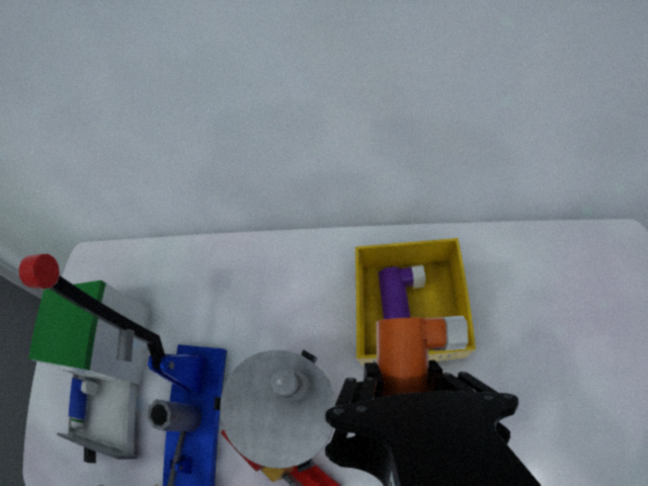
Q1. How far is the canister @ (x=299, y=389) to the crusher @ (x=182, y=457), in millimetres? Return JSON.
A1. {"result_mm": 245}

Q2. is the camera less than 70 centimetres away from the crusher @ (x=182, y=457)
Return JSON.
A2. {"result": true}

